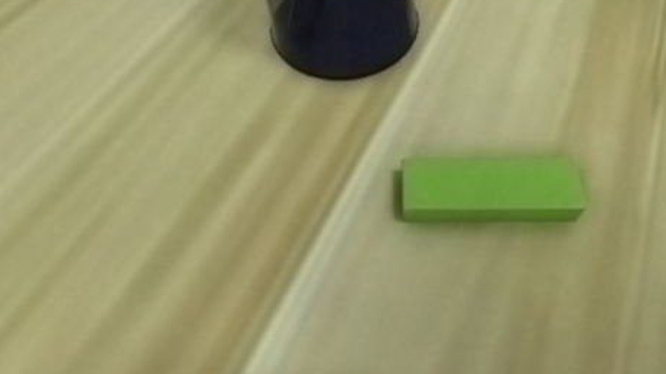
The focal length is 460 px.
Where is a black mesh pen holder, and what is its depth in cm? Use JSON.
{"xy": [343, 25], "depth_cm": 21.1}
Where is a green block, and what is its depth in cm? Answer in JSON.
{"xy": [456, 184], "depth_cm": 18.8}
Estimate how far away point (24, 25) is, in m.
0.267
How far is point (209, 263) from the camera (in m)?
0.186
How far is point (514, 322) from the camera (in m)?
0.171
